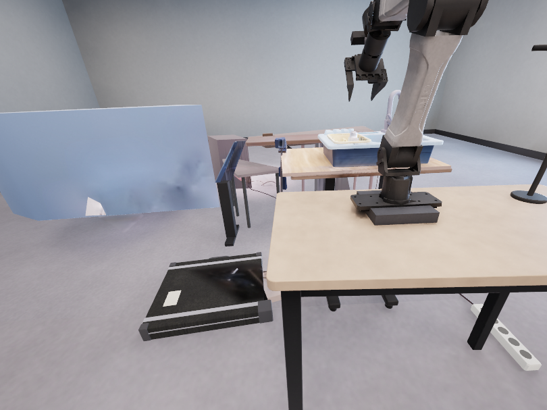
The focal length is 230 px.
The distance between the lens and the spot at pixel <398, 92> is 0.90 m.
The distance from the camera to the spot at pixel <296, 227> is 0.52 m.
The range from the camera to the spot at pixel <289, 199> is 0.66 m.
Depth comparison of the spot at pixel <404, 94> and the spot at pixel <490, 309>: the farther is the spot at pixel <490, 309>.
